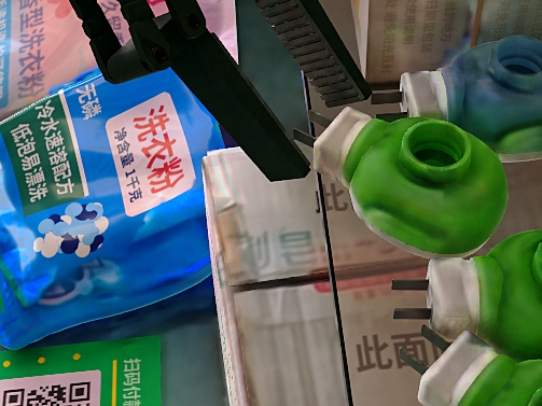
<question>I need the actual distance from the green plug at <415, 178> to the spot at <481, 164>, not the on-screen one. In millimetres, please. Number only.</question>
<answer>27</answer>
<question>Is the camera more than 200 millimeters away from the spot at <481, 164>?</question>
<answer>yes</answer>
<question>Distance of the spot at <281, 229> from the lens, in millimetres? Number only.</question>
<answer>502</answer>
<question>I want to know how far the green plug at <415, 178> is from the camera. In millimetres, please. Number only.</question>
<answer>350</answer>
<question>What distance separates the spot at <227, 63> from the camera, in millimetres? Number only.</question>
<answer>350</answer>
<question>The spot at <524, 46> and the spot at <193, 273>: which one is nearer to the camera?</question>
<answer>spot at <524, 46></answer>
